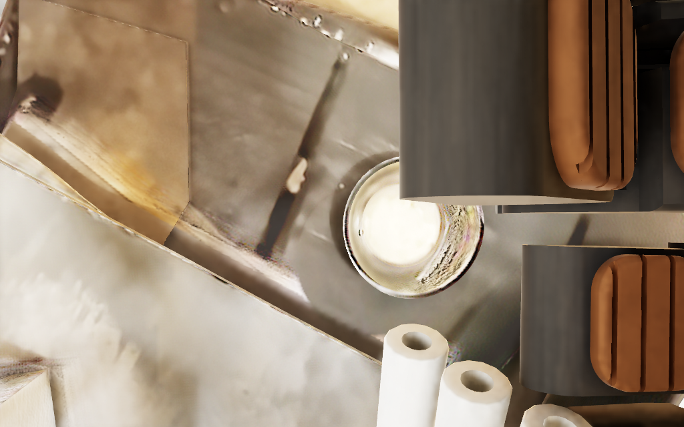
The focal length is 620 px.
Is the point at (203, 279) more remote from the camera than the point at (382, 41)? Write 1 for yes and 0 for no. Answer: 0
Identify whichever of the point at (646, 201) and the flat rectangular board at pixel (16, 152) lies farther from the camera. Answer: the flat rectangular board at pixel (16, 152)
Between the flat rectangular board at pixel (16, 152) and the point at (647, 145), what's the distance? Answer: 37.6 cm
